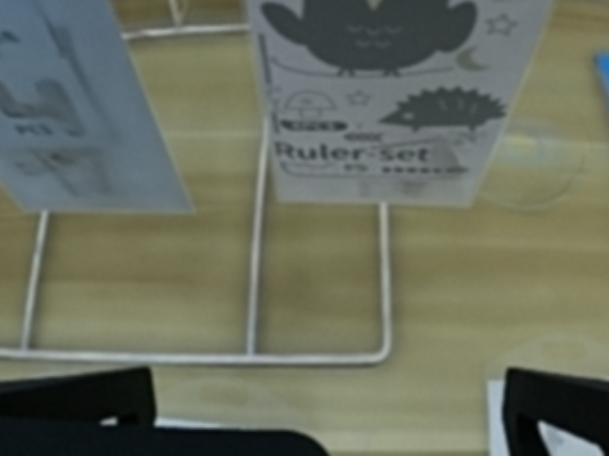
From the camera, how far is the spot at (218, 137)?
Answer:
34.8 centimeters.
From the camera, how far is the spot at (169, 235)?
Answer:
32.5 centimeters.
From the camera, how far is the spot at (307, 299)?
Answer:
30.5 centimeters.
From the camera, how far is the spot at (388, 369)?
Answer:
28.8 centimeters.
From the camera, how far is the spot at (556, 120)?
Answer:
34.1 centimeters.
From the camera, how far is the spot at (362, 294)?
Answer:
30.5 centimeters.
